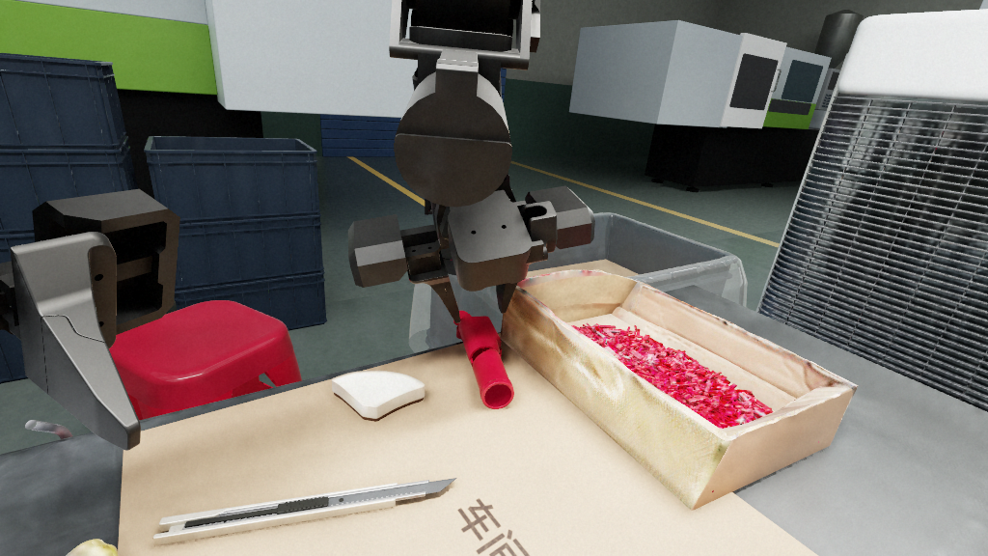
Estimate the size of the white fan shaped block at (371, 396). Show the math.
Real span ~ 6.9 cm
Endpoints: (335, 396), (424, 396)
Span in the image = 424 - 335 = 89 px
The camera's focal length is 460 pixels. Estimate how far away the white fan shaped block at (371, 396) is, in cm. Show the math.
Depth = focal length * real span / span in the image = 460 * 6.9 / 89 = 35.7 cm
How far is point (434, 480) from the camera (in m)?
0.293
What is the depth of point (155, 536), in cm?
23.6
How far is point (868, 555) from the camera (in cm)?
27.3
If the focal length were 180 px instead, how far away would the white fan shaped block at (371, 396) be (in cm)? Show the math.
Depth = focal length * real span / span in the image = 180 * 6.9 / 89 = 14.0 cm
